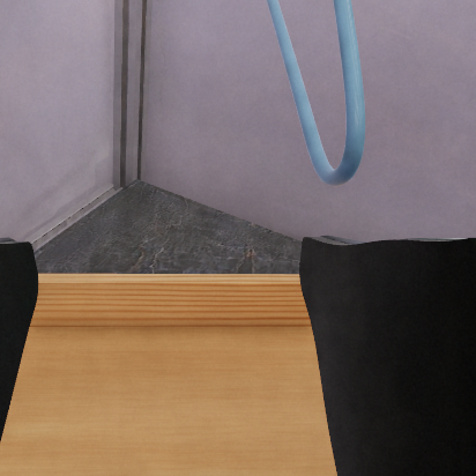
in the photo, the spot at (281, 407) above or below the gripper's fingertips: below
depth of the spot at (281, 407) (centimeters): 52.1
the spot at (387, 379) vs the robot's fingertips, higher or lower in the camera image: lower
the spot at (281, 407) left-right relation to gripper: right
